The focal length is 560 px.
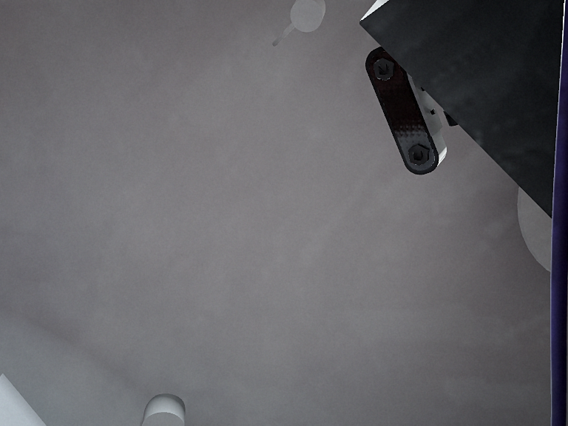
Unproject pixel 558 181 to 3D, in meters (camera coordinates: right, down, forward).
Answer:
(0.073, -0.008, 0.148)

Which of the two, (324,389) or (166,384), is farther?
(324,389)

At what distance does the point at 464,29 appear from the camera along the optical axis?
393mm

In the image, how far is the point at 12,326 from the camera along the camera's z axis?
1668 mm

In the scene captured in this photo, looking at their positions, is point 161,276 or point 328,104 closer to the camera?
point 161,276

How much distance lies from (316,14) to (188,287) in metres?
0.921

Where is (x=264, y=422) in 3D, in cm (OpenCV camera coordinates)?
(-6.5, 70.4, 188.0)

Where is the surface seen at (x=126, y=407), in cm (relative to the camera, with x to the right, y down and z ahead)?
(-49.4, 61.0, 176.2)

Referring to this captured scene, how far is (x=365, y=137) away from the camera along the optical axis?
1934mm

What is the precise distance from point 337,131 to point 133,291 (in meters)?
0.849

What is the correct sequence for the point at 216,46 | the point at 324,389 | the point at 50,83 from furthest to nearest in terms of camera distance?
the point at 324,389, the point at 216,46, the point at 50,83

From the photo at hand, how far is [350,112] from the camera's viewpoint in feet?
6.284

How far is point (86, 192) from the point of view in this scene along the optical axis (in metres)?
1.706

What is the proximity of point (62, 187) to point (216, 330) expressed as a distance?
651 millimetres

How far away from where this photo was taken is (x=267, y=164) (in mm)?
1848

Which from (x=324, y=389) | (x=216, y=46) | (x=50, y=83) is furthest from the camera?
(x=324, y=389)

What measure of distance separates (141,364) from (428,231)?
42.55 inches

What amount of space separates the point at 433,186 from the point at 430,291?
37.9 centimetres

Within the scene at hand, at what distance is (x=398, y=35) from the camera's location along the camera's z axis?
0.457m

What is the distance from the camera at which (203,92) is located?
70.26 inches

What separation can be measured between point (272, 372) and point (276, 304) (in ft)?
0.754

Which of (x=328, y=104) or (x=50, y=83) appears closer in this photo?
(x=50, y=83)

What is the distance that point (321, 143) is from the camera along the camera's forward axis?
1.893m
